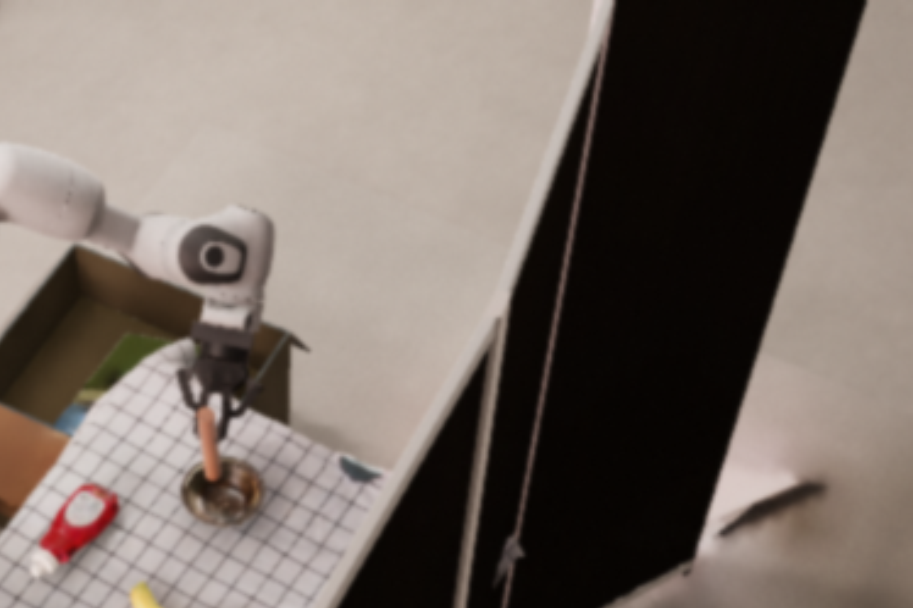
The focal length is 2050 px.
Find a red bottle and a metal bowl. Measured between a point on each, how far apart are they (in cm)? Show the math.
Red bottle: at (79, 516), depth: about 317.2 cm
Metal bowl: at (225, 492), depth: about 326.5 cm
Difference across the image: about 22.2 cm
Depth difference = 326.5 - 317.2 = 9.3 cm
Straight-line distance = sqrt(difference across the image^2 + depth difference^2) = sqrt(22.2^2 + 9.3^2) = 24.1 cm
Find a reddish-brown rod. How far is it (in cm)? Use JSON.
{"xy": [206, 421], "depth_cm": 298.6}
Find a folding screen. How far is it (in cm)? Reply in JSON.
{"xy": [670, 338], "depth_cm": 329.3}
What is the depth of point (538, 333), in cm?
274.9
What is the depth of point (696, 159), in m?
2.933
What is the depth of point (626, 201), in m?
2.905
